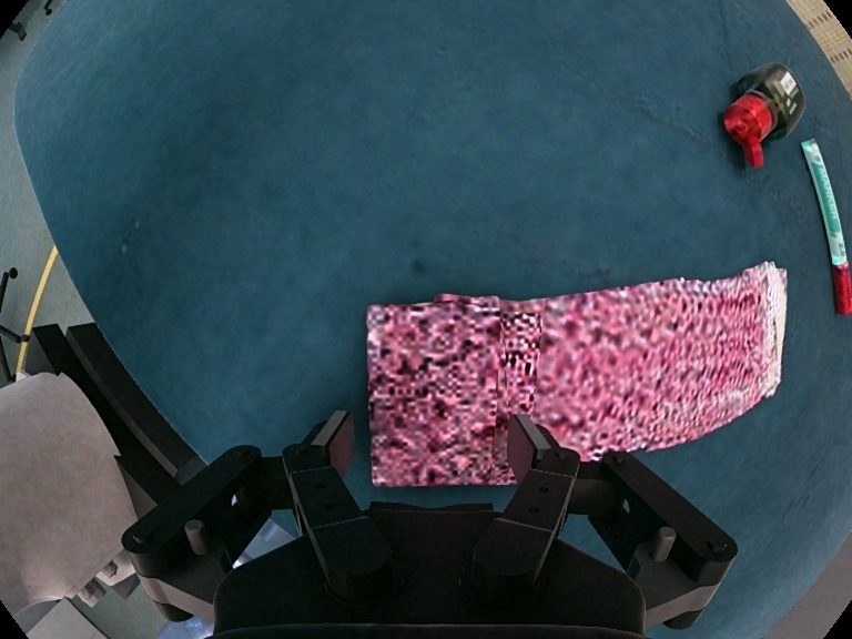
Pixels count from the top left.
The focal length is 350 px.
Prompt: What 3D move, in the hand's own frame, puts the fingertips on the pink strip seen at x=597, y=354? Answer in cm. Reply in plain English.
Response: 8.1cm right, 3.2cm up and 1.4cm forward in the hand's frame.

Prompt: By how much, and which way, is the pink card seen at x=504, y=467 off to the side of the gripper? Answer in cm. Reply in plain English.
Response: Just about 3.6cm right.

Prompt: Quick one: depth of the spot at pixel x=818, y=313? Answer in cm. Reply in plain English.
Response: Maybe 15.3cm.

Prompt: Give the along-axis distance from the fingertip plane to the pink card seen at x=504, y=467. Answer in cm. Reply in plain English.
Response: Approximately 0.9cm.

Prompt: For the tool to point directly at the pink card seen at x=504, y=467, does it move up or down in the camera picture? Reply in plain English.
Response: Camera frame says down.

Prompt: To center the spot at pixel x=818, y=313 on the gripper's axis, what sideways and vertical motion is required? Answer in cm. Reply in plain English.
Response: Shift it 31.1cm right and 5.4cm up.

